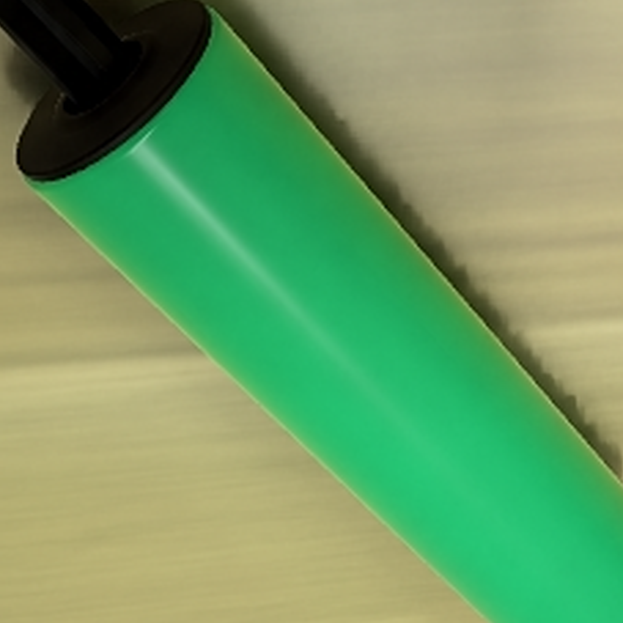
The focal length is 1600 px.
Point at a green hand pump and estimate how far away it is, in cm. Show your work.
Position in the image: (218, 168)
Edges: (156, 306), (334, 150)
Apparent size = √((334 - 156)² + (306 - 150)²) = 237 px
Physical size ≈ 2.9 cm
Distance from the camera = focal length · physical size / apparent size = 1600 · 2.9 / 237 = 19.6 cm
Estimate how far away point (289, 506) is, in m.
0.250
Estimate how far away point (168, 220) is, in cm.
18.2
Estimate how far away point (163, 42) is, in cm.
18.5
